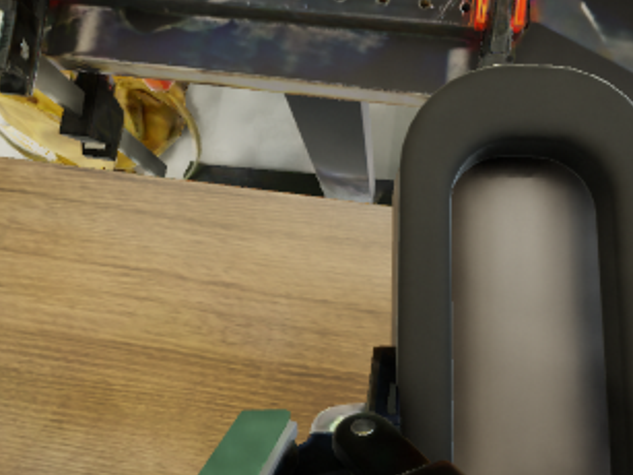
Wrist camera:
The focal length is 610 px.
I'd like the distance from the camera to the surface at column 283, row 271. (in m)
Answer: Roughly 0.391 m
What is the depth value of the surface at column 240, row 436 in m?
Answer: Roughly 0.111 m
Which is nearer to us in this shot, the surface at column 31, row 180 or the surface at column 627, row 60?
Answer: The surface at column 627, row 60
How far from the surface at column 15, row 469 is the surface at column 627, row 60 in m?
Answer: Roughly 0.440 m
